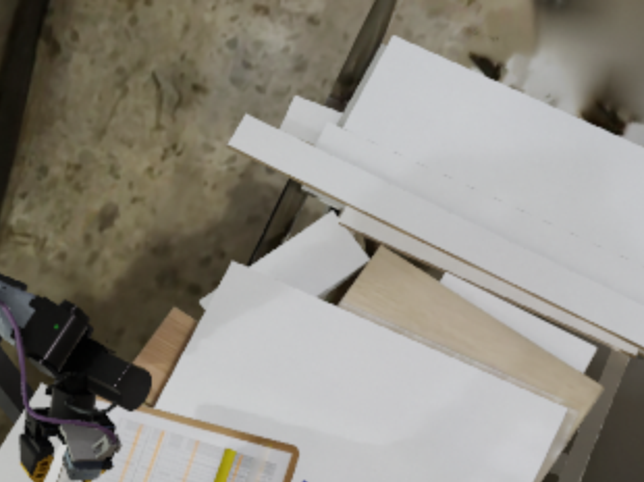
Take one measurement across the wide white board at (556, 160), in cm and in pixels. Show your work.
Real size ≈ 17.9 cm
Edges: (532, 213), (577, 116)
Size in pixels = √((577 - 532)² + (213 - 116)²) = 107 px
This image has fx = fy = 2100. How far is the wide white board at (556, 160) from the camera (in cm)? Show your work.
Depth = focal length × real size / size in pixels = 2100 × 17.9 / 107 = 351.3 cm
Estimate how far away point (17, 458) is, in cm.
303.3
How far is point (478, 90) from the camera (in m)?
3.40
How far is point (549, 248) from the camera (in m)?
3.33
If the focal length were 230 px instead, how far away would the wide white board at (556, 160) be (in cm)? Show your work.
Depth = focal length × real size / size in pixels = 230 × 17.9 / 107 = 38.5 cm
